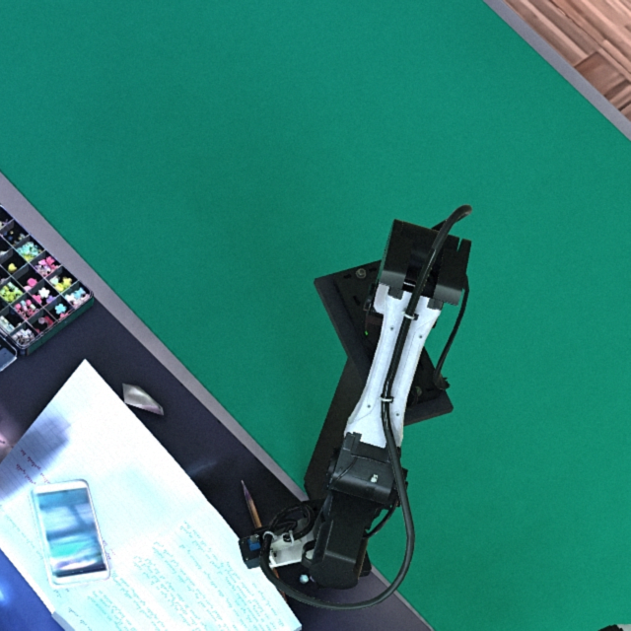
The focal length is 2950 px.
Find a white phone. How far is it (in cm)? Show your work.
Location: (62, 543)
Edge pixels: (38, 541), (98, 526)
Apparent size = √((98 - 38)² + (541 - 526)²) = 62 px
True size ≈ 7.4 cm
Distance = focal length × true size / apparent size = 2950 × 7.4 / 62 = 352.1 cm
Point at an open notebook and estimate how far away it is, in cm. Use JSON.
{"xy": [155, 547], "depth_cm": 348.1}
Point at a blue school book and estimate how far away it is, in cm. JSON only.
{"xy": [6, 597], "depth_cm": 344.7}
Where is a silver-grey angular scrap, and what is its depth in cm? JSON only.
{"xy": [143, 401], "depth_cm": 360.6}
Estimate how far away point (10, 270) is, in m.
3.68
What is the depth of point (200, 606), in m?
3.45
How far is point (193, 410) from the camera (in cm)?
362.3
